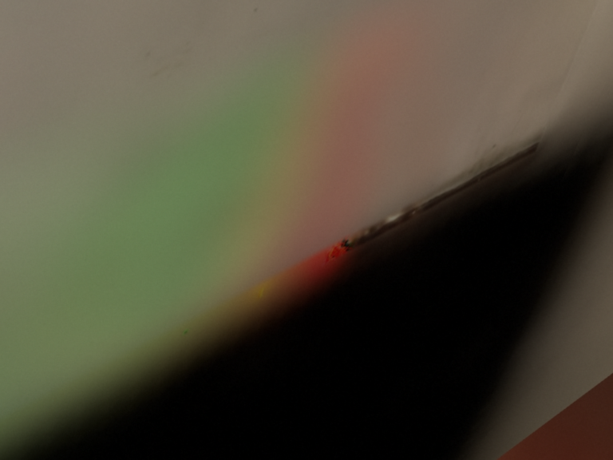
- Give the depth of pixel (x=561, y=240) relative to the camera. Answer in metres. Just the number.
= 1.72
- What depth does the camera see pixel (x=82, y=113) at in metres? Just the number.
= 0.84
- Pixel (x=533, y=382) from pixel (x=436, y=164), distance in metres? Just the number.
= 0.91
